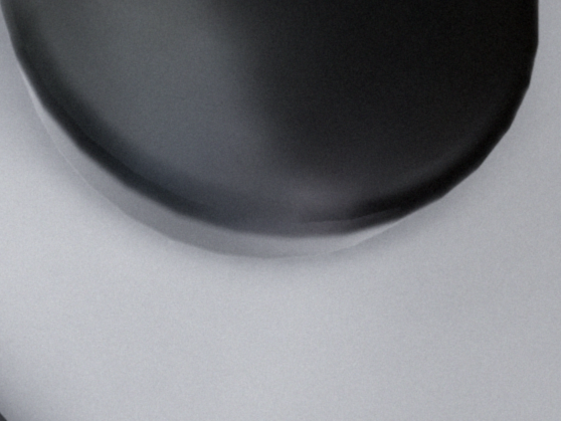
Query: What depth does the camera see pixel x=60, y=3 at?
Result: Approximately 9.8cm.
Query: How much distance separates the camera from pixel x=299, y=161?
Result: About 9.9cm from the camera.
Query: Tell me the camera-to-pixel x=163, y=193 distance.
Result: Somewhere near 9.8cm.
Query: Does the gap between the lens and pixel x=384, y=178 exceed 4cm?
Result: Yes.
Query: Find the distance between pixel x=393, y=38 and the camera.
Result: 10.3cm from the camera.
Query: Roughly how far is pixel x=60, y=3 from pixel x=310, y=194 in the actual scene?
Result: Approximately 4.2cm.
